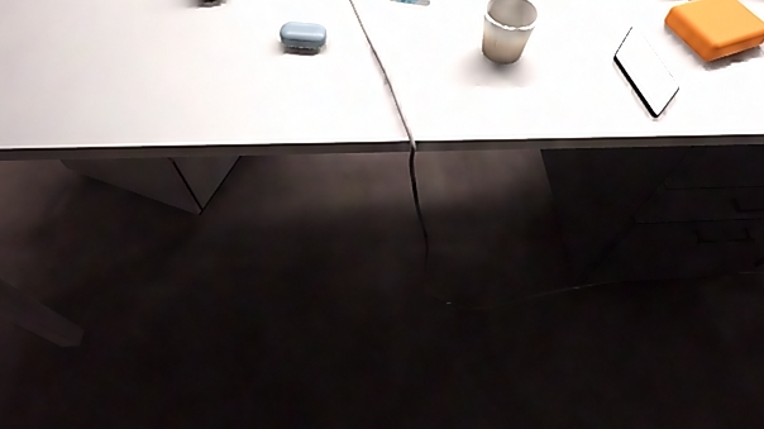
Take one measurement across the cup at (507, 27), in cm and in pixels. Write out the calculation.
Actual size ≈ 6.8 cm
Opposite edges: (483, 27), (533, 29)
Size in pixels = √((533 − 483)² + (29 − 27)²) = 50 px
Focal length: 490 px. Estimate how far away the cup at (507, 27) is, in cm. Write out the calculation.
Depth = focal length × actual size / size in pixels = 490 × 6.8 / 50 = 66.6 cm
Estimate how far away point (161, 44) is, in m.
0.69
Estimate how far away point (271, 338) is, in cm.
117.9
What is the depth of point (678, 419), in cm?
113.8
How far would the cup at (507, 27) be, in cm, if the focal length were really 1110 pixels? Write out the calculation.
Depth = focal length × actual size / size in pixels = 1110 × 6.8 / 50 = 151.0 cm
